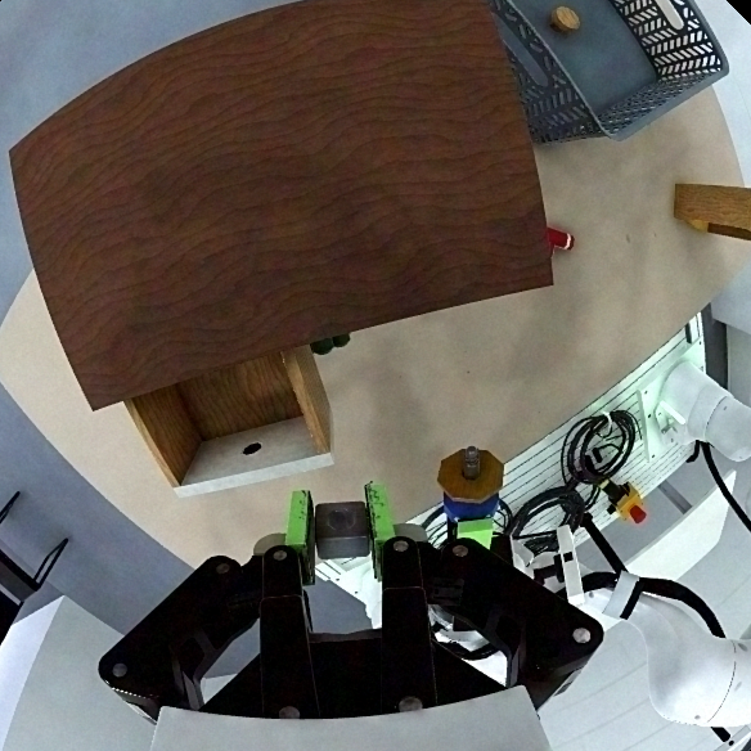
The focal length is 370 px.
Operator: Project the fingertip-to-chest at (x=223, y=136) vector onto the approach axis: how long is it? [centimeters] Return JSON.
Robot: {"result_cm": 0.6}
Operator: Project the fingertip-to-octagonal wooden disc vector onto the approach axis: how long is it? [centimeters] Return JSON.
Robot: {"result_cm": 4.1}
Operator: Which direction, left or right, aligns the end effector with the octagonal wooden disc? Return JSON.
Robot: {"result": "right"}
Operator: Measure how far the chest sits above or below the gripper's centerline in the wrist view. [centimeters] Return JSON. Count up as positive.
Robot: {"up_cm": 15.4}
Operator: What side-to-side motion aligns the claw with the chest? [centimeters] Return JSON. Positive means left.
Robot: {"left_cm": 4.3}
